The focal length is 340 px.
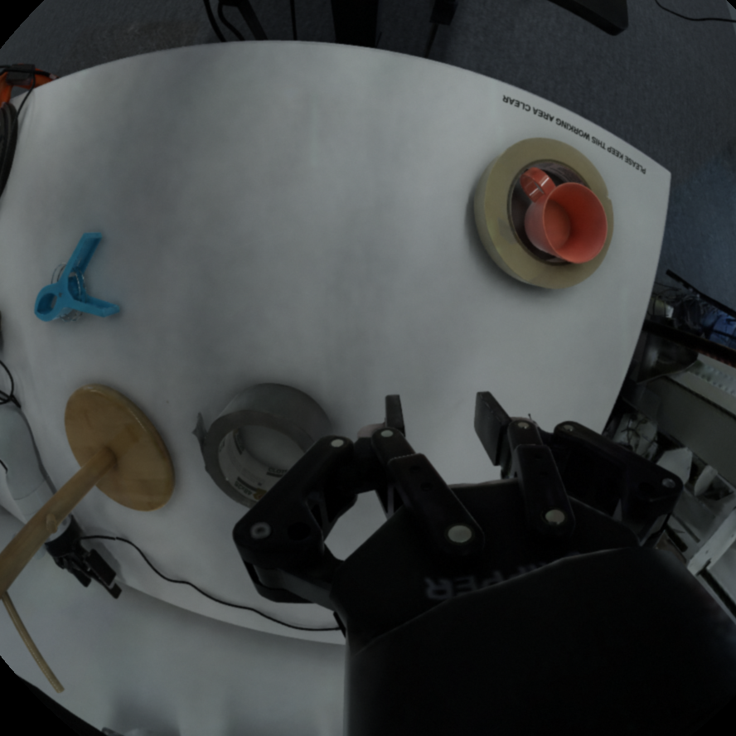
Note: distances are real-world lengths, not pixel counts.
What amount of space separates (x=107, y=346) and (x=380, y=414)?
0.898ft

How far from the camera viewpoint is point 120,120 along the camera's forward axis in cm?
19.0

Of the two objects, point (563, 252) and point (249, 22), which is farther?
point (249, 22)

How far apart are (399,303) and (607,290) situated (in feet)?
0.620

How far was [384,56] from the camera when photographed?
7.12 inches

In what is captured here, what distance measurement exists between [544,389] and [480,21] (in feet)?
3.996

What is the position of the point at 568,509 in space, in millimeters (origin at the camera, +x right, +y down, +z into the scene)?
(50, 36, 70)

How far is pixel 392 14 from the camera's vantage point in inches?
25.32

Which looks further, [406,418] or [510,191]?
[406,418]

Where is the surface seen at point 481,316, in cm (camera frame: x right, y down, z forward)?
(8.9, -4.0, 25.2)

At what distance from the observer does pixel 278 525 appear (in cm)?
7.8

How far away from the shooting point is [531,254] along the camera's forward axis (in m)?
0.211

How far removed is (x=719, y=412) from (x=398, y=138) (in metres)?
0.885

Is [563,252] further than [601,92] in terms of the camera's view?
No

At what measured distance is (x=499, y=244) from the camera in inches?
8.26

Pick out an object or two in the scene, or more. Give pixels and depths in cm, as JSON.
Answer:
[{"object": "masking tape", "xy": [492, 229], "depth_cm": 20.6}, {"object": "grey duct tape roll", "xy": [302, 423], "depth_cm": 23.6}, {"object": "wooden holder", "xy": [104, 448], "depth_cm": 28.2}, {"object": "red plastic cup", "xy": [576, 214], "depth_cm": 21.0}, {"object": "blue plastic clamp", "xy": [71, 294], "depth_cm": 23.2}]

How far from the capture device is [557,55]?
0.659m

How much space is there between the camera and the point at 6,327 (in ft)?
0.841
